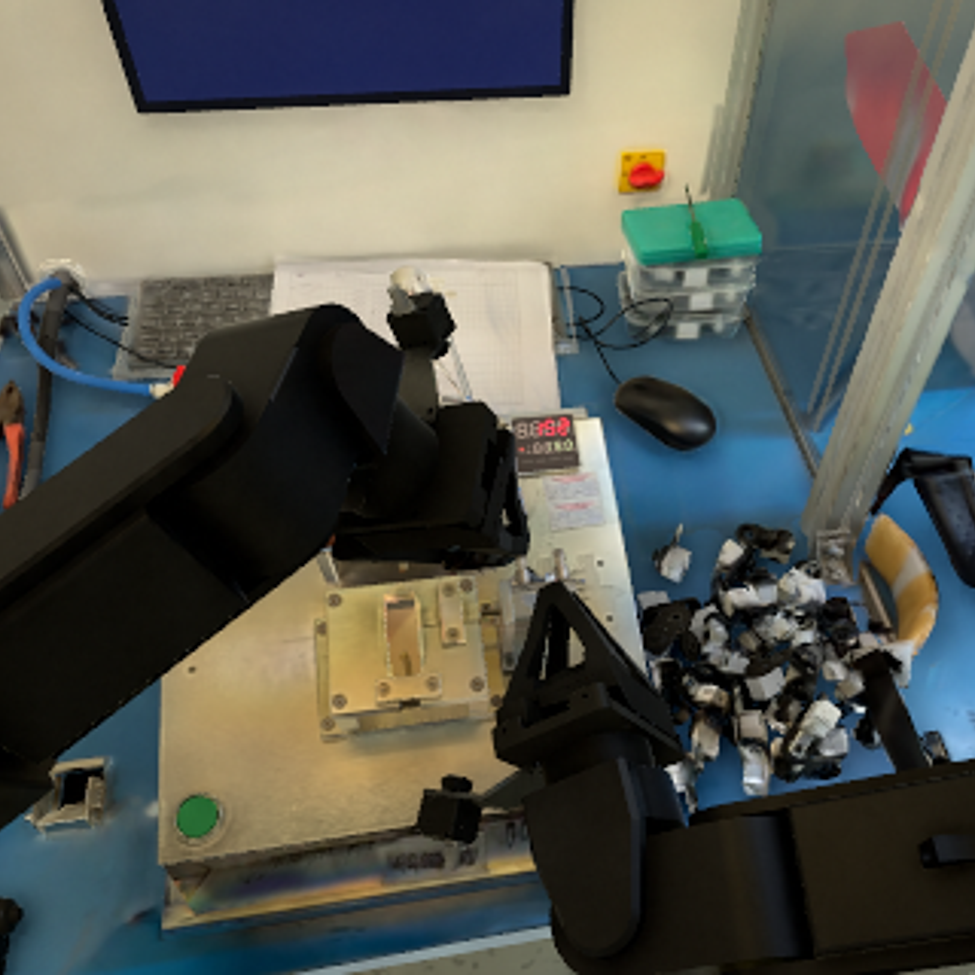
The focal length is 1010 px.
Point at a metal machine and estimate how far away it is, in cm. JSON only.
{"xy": [361, 629], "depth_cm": 63.1}
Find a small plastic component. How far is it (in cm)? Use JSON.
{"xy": [799, 684], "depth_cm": 80.8}
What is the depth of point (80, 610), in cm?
36.8
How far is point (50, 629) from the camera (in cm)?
36.5
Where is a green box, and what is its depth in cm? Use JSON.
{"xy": [653, 236], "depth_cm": 103.0}
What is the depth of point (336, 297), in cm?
108.5
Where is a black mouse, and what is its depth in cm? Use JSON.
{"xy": [671, 425], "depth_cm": 99.1}
